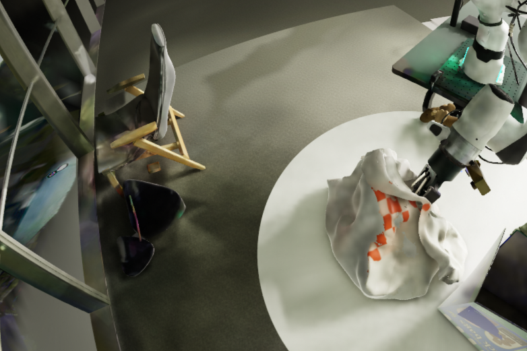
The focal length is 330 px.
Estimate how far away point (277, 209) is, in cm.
84.2
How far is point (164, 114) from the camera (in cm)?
188.5
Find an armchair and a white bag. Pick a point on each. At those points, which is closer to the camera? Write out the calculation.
Armchair: at (126, 135), depth: about 177.1 cm
White bag: at (368, 247), depth: about 65.9 cm
Comparison: 65.9 < 177.1
Closer to the camera: white bag
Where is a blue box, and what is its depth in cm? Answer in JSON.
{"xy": [497, 306], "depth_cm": 65.9}
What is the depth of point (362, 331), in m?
0.667
